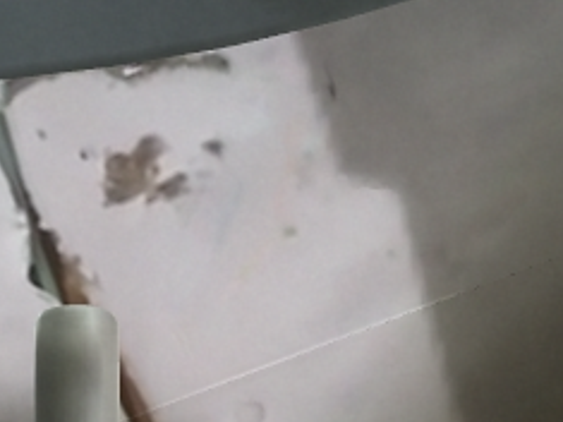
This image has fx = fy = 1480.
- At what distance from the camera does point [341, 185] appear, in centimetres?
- 23.8 cm.
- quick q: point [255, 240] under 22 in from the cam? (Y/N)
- Y
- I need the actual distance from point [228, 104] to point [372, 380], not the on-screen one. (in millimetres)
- 53 mm
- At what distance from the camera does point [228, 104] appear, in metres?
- I'd estimate 0.232 m.
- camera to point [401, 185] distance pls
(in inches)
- 9.4 in from the camera.
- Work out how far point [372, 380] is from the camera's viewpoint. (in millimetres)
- It's about 249 mm away.
